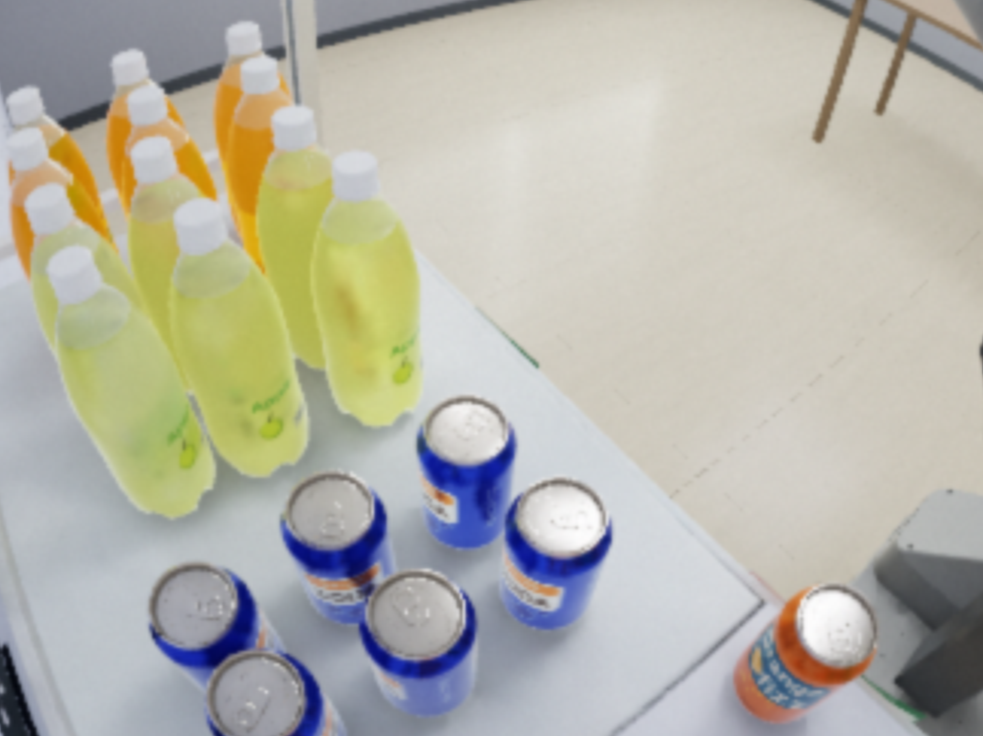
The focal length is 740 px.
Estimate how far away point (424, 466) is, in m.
0.455
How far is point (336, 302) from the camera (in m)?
0.487
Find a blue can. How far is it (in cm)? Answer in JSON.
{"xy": [278, 691], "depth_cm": 32.9}
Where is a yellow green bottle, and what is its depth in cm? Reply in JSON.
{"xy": [345, 272], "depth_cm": 47.3}
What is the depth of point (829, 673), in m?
0.361
